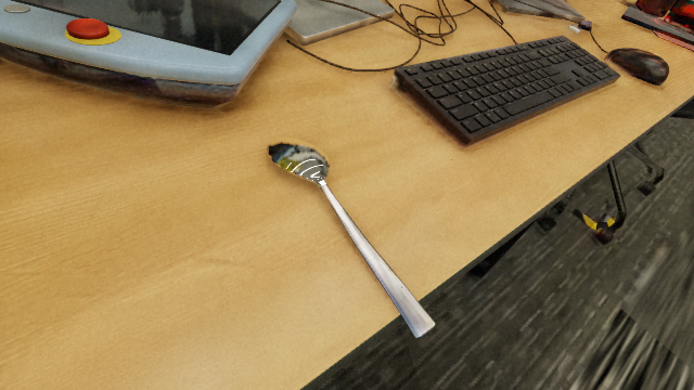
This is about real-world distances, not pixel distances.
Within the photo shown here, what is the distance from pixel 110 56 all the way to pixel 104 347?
207mm

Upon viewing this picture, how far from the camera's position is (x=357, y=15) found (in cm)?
51.9

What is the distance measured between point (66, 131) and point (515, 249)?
1326mm

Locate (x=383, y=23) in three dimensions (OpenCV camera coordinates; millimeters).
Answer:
(57, -272, 557)

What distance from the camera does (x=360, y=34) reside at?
1.671 ft

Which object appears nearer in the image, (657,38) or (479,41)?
(479,41)

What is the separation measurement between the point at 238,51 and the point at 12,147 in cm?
17.7

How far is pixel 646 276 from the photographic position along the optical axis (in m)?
1.325

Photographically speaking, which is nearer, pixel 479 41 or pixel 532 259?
pixel 479 41

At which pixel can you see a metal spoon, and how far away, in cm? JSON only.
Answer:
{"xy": [301, 159], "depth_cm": 27.5}

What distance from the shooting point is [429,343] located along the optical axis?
96.3 cm

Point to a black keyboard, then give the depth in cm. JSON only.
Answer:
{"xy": [490, 91], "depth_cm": 42.7}

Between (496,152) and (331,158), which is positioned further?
(496,152)

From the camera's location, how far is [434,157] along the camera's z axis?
349 millimetres

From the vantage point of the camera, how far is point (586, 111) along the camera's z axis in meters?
0.503

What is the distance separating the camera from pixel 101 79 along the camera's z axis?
0.933 ft

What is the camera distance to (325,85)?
39.6cm

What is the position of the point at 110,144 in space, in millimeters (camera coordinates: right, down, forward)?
(-181, -39, 269)

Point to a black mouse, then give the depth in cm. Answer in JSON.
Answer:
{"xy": [648, 67], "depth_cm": 63.4}

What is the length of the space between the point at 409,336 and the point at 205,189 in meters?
0.852
